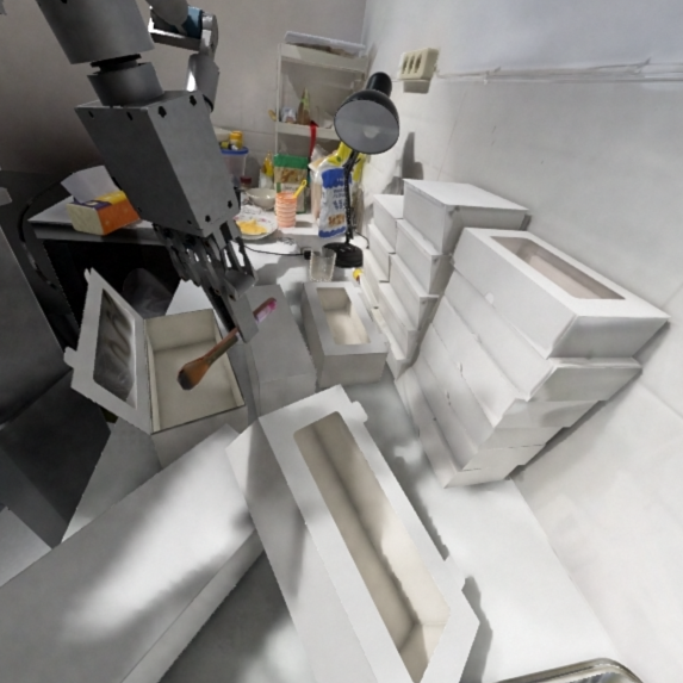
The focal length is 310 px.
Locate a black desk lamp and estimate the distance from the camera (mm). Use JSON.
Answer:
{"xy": [361, 130], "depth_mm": 745}

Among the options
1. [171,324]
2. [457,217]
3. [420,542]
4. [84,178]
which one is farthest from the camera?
[84,178]

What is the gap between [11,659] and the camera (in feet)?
0.74

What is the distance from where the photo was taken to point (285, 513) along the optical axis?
28.8 cm

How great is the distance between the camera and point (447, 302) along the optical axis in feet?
1.55

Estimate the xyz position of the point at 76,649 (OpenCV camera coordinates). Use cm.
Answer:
(-19.2, 21.7, 23.8)

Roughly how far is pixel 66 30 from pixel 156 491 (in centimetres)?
37.3

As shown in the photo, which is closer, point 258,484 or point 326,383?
point 258,484

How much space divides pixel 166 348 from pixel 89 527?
1.206 feet

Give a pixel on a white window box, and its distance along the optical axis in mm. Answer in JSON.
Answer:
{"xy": [413, 635], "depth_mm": 282}

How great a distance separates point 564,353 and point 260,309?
0.32 meters

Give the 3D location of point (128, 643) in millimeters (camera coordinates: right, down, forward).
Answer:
(-160, 220, 247)

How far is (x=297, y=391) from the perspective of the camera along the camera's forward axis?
0.47 meters

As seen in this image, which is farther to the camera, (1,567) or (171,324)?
(1,567)

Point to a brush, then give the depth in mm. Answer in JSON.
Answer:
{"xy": [188, 383], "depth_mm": 297}

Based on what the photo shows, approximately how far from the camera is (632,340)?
321mm

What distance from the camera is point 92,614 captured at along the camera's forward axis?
0.25 meters

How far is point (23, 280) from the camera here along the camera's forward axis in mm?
375

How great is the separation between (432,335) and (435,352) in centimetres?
2.8

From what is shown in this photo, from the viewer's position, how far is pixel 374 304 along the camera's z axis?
2.373 ft
